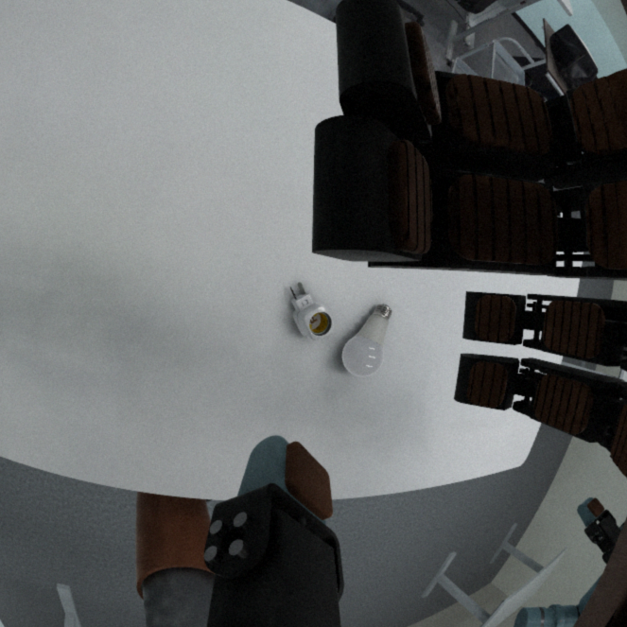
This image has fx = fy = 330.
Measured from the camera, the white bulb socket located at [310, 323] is 17.6 in away.
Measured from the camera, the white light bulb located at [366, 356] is 17.4 in away.
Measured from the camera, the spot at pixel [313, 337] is 16.6 in away.
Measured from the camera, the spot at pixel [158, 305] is 14.8 in away.
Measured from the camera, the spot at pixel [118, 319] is 14.0 in away.
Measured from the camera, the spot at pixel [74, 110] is 11.0 in away.
